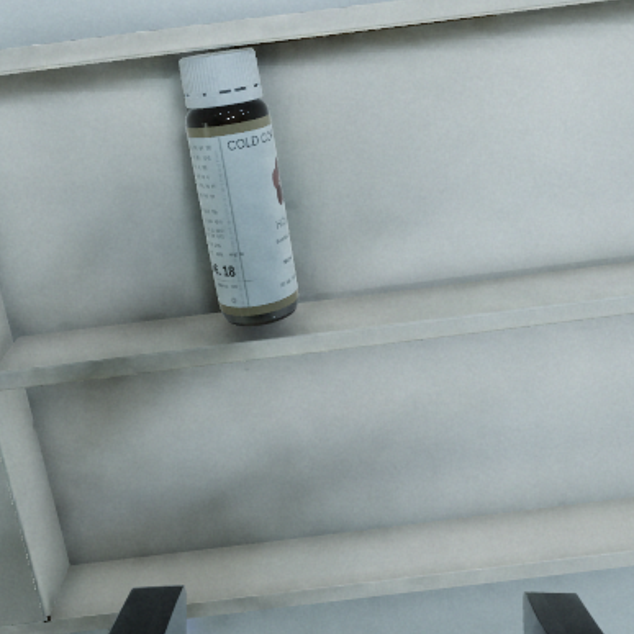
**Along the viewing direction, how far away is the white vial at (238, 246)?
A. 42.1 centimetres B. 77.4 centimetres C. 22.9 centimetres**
C.

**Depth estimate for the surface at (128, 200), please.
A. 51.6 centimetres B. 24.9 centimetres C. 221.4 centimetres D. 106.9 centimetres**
B.

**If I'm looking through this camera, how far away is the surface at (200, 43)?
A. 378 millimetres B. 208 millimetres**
B.

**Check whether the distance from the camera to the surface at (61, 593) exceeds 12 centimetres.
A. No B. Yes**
B.

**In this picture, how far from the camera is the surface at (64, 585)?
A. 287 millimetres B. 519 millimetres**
A.

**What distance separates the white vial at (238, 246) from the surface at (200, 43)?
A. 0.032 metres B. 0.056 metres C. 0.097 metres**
B.

